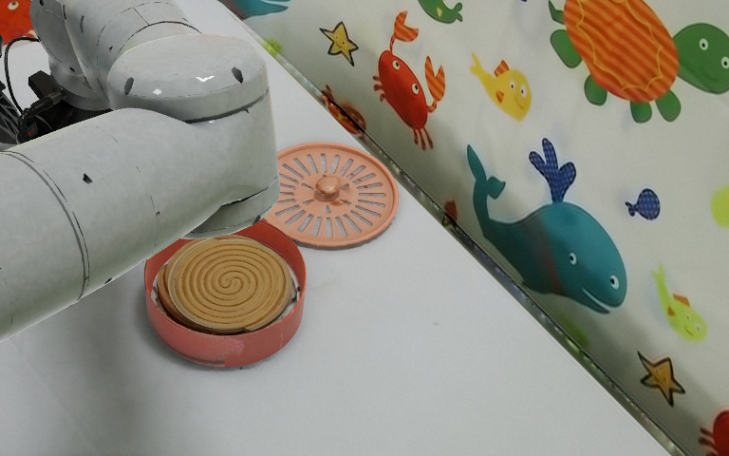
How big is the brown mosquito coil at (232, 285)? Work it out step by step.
Actual size: about 12.0 cm
Opposite edges: (168, 282), (292, 289)
Size in the image = sqrt((292 - 168)^2 + (289 - 282)^2) = 124 px
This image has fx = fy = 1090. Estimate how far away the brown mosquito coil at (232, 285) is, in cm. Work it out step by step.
Distance from the camera = focal length * actual size / size in the image = 1090 * 12.0 / 124 = 105.5 cm
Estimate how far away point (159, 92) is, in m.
0.644
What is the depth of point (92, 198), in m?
0.581
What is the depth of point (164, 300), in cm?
104.4
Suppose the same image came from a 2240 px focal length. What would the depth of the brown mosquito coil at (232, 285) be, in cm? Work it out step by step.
Distance from the camera = focal length * actual size / size in the image = 2240 * 12.0 / 124 = 216.8 cm
